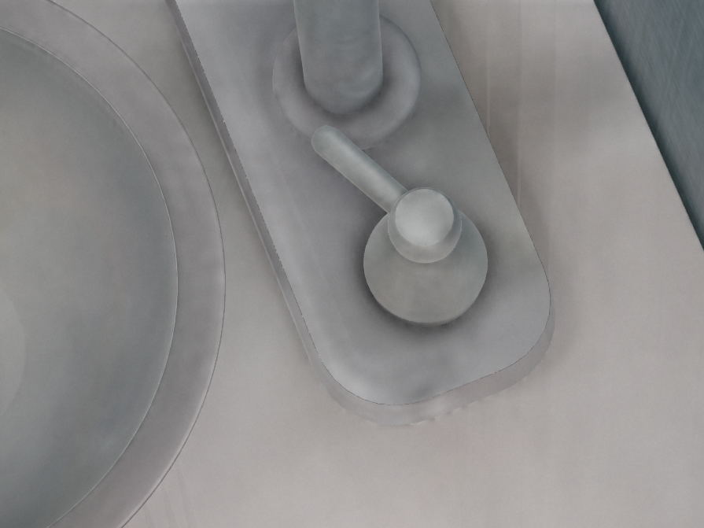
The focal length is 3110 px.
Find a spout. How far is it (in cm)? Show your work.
Location: (355, 49)
Edges: (301, 58), (381, 52)
Span in the image = √((381 - 301)² + (58 - 52)²) = 80 px
Real span ≈ 1.8 cm
Distance from the camera = focal length · real span / span in the image = 3110 · 1.8 / 80 = 70.0 cm
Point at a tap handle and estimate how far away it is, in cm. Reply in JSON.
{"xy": [431, 250], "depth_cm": 66.9}
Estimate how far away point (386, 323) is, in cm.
71.1
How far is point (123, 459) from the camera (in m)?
0.717
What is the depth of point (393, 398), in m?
0.706
